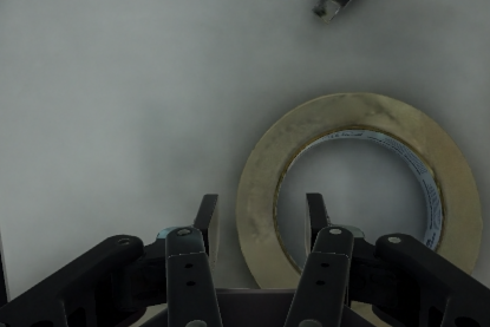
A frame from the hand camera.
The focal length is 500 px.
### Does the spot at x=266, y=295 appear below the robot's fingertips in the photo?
Yes.

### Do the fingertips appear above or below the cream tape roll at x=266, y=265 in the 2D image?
Above.

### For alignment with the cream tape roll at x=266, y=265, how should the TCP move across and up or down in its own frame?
Right by 0.1 cm, then down by 2.9 cm.

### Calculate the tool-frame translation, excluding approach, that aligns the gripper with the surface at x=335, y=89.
Right by 3.8 cm, then up by 4.3 cm.

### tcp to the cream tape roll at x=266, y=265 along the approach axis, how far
Roughly 0.9 cm.

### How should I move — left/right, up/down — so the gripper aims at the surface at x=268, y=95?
Right by 0.1 cm, then up by 4.0 cm.

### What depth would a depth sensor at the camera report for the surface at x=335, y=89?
Roughly 27.0 cm.

